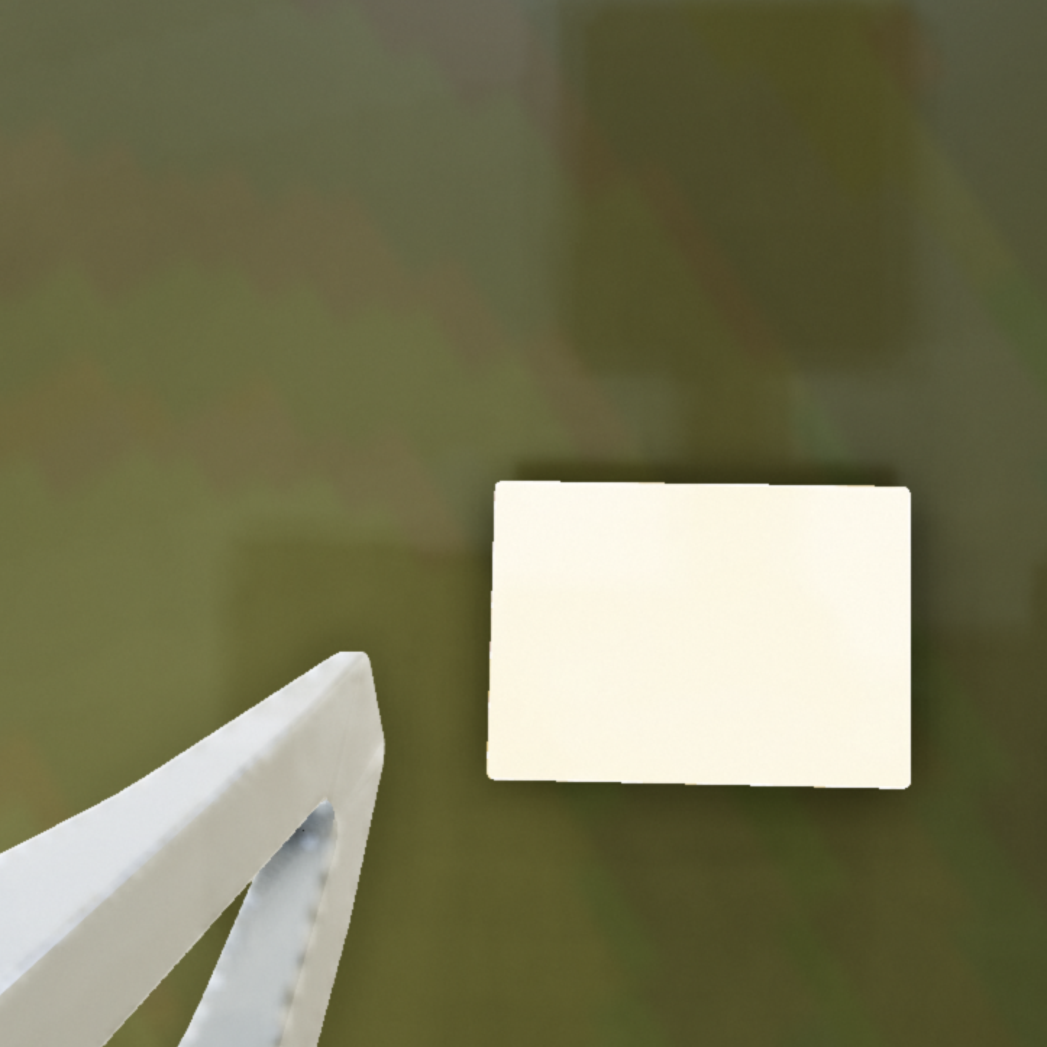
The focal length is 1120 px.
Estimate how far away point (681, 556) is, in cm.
12.8
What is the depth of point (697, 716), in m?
0.13
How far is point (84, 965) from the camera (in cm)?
6.6
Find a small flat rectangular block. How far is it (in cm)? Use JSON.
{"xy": [671, 690], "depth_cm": 12.7}
